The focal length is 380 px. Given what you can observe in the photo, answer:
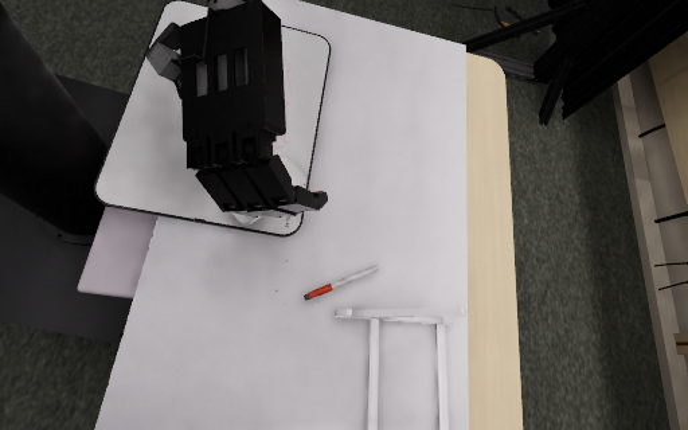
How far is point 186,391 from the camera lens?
19.25 inches

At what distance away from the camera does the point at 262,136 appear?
0.372 m

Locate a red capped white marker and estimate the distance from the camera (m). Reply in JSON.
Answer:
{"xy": [370, 270], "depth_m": 0.583}

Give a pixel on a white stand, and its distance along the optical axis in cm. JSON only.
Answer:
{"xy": [440, 364], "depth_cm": 56.1}

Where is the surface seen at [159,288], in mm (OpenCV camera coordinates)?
(-254, 101, 522)

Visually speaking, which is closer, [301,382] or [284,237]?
[301,382]

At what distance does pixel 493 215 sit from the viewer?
0.704 meters

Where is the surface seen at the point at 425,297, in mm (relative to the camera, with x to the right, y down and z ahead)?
(129, 131, 600)

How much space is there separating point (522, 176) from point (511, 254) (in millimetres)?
1024

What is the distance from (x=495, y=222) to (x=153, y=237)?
0.573 m

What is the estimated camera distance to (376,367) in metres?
0.540

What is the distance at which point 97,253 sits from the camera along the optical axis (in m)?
0.560

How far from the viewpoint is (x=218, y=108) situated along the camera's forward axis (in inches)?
15.39

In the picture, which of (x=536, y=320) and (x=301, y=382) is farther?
(x=536, y=320)

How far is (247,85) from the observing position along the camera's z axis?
378mm

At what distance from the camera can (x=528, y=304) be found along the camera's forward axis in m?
1.396

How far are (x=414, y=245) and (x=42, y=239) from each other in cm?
72.8

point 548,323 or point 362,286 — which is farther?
point 548,323

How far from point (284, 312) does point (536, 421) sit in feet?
3.801
